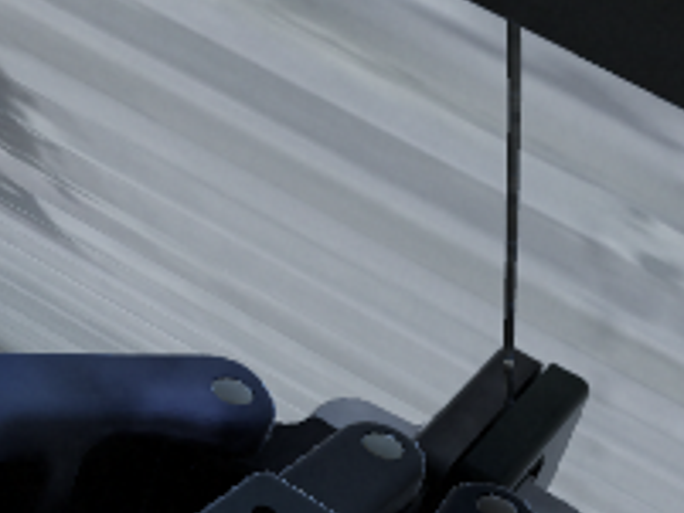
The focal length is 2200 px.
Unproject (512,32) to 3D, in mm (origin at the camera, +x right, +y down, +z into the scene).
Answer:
(14, -19, 188)

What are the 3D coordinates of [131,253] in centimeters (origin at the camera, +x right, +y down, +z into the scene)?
(-4.8, -0.1, 49.7)

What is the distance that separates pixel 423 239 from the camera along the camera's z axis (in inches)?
14.52

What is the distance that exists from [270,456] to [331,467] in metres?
0.010

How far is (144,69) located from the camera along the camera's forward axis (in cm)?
37.7

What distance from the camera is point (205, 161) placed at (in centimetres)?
40.1

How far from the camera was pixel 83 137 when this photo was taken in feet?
1.422

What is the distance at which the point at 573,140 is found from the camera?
0.296 meters

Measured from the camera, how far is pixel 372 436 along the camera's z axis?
263mm

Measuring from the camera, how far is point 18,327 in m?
0.732

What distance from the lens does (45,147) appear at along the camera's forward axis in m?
0.458

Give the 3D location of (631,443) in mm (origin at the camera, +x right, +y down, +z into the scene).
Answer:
(53, 34, 403)

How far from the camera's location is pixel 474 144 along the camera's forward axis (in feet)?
1.047
